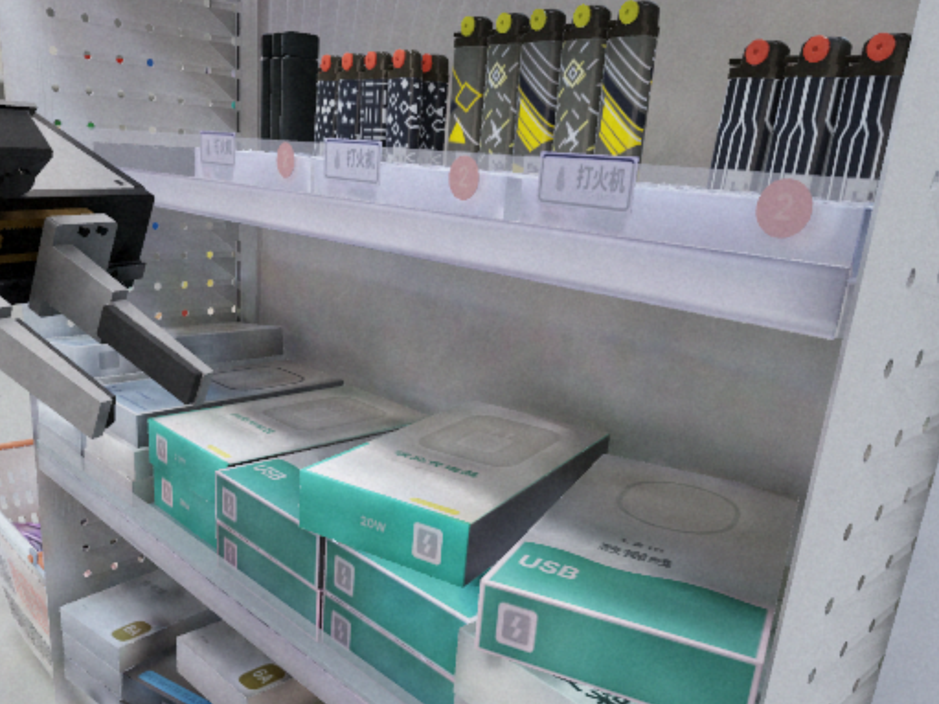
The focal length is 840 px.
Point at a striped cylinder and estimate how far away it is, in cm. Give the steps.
Location: (792, 131)
Edges: (779, 100), (837, 110)
Apparent size = √((837 − 779)² + (110 − 100)²) = 59 px
Real size ≈ 1.9 cm
Distance = focal length × real size / apparent size = 840 × 1.9 / 59 = 27.1 cm
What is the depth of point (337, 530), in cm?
40.2
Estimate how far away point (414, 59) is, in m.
0.39
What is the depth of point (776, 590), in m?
0.32
